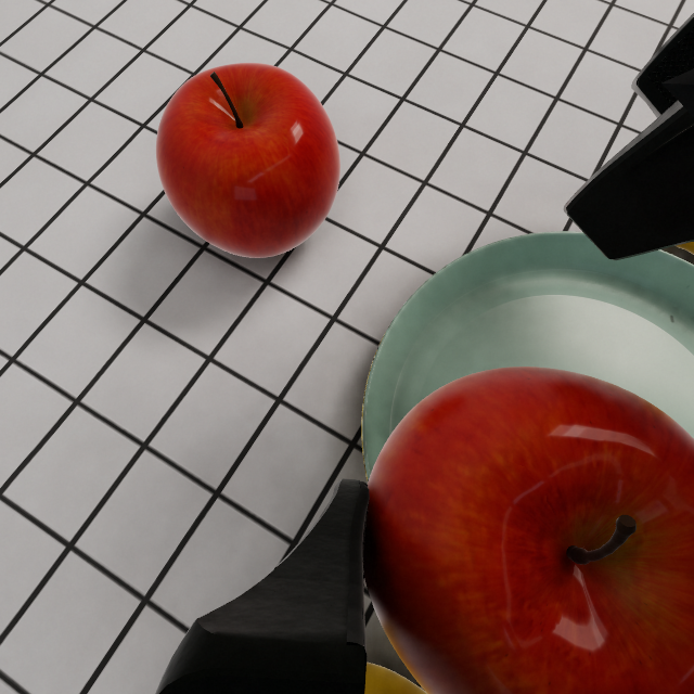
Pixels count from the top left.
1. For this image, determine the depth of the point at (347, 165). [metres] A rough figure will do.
0.27 metres.
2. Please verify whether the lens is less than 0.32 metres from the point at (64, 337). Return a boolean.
True
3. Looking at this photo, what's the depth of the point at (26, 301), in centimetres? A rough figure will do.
24 centimetres.
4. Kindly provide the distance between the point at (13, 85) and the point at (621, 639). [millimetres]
387 millimetres.
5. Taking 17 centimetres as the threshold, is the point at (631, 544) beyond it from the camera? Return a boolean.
False
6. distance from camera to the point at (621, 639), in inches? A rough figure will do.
3 inches.
